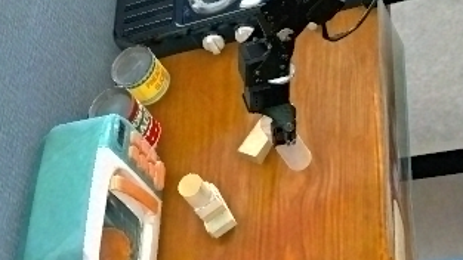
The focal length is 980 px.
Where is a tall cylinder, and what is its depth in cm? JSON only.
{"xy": [296, 154], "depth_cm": 111.3}
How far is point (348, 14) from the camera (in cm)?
132.7
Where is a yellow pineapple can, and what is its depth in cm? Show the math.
Position in the image: (151, 84)
Edges: (119, 54), (163, 97)
Apparent size = sqrt((163 - 119)**2 + (97 - 54)**2) = 62 px
Real size ~ 8.7 cm
Depth = focal length * real size / apparent size = 980 * 8.7 / 62 = 137.5 cm
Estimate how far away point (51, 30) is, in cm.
130.1
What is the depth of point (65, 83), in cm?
130.7
